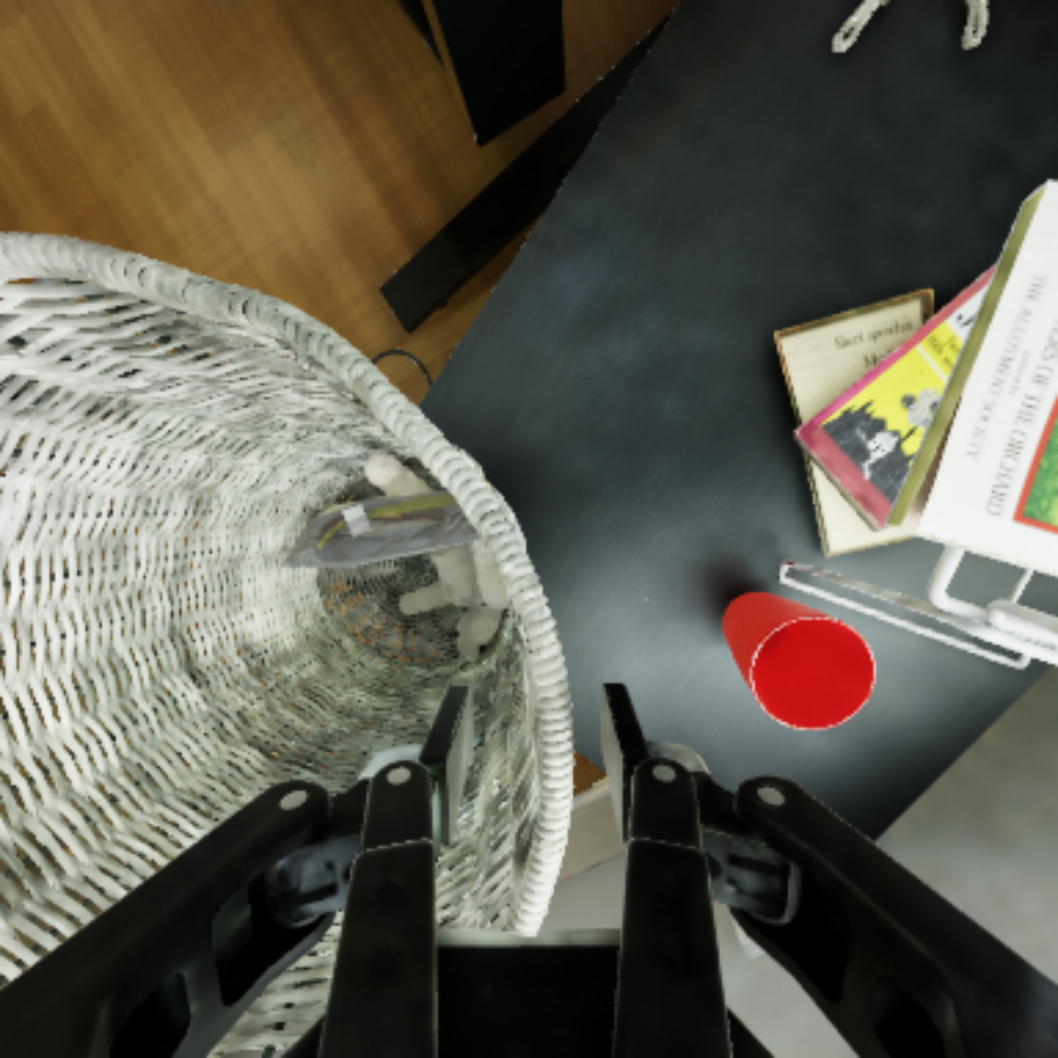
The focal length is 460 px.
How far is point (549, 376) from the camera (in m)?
0.382
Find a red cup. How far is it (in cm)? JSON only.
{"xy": [797, 679], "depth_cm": 34.6}
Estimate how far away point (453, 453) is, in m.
0.113
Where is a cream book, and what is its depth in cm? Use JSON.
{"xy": [863, 340], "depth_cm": 34.3}
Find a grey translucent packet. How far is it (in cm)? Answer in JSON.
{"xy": [395, 527], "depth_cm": 32.4}
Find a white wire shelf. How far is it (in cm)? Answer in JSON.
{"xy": [996, 613], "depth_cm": 18.8}
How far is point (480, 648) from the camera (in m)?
0.374
